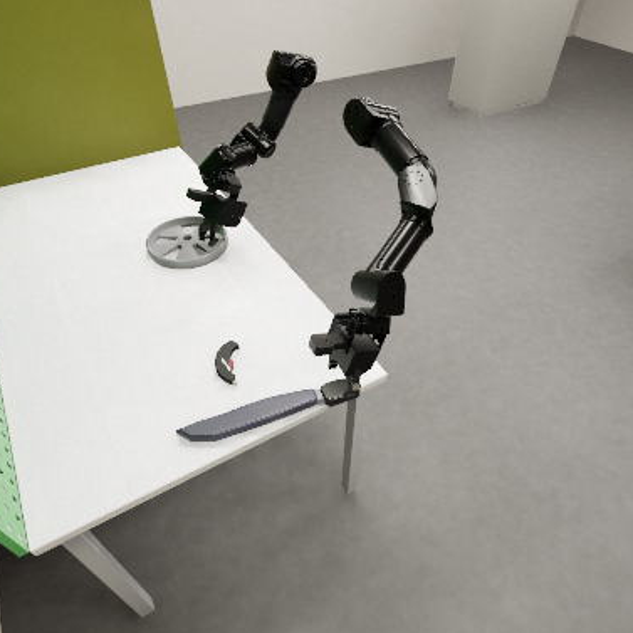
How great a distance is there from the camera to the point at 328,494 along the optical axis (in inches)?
69.72

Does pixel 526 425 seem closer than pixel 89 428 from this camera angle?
No

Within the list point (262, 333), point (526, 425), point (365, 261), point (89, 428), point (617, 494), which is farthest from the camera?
point (365, 261)

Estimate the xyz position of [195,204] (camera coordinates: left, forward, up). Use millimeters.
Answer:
(500, 1963, 463)

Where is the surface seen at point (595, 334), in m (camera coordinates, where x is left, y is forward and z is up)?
(-1.465, 2.398, -0.098)

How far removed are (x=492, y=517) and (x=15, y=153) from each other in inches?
96.25

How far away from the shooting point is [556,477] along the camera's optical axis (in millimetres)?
1812

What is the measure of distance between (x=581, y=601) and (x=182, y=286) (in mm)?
1715

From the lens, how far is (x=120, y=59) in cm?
203.5

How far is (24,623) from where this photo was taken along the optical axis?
1460mm

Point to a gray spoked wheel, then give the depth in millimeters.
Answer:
(178, 224), 1815 millimeters

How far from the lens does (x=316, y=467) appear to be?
6.089 ft

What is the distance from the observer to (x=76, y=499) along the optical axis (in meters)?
1.028

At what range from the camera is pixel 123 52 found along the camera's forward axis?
79.82 inches

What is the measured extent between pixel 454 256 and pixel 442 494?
5.289ft

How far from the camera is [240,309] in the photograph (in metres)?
1.487

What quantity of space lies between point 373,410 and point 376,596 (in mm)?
766

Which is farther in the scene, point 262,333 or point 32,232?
point 32,232
